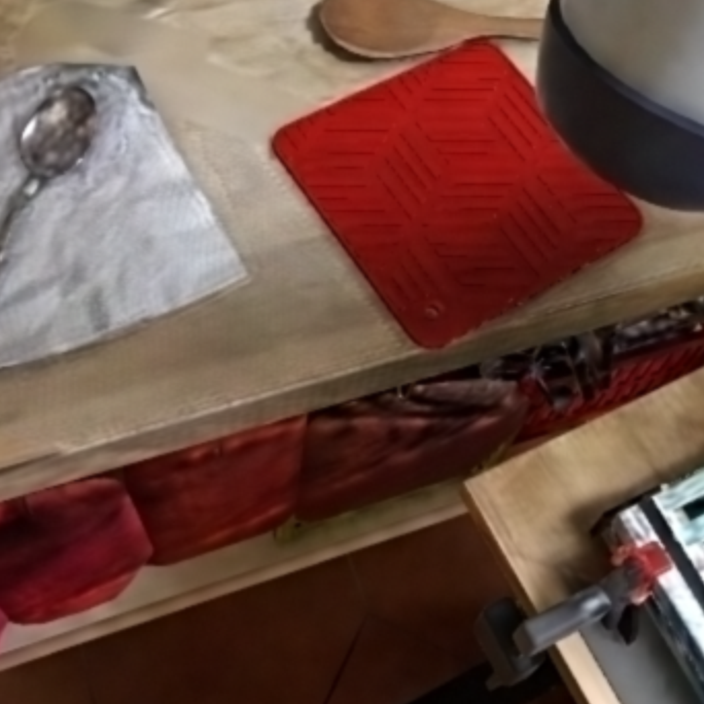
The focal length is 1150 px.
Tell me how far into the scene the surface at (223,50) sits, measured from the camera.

784 mm.

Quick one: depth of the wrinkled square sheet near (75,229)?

705 mm.

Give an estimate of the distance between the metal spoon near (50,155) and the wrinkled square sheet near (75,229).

57 mm.

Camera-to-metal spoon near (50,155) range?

725 mm.

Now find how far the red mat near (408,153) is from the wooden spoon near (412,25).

112 mm.

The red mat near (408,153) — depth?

755 mm.

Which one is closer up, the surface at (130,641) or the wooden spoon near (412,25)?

The wooden spoon near (412,25).

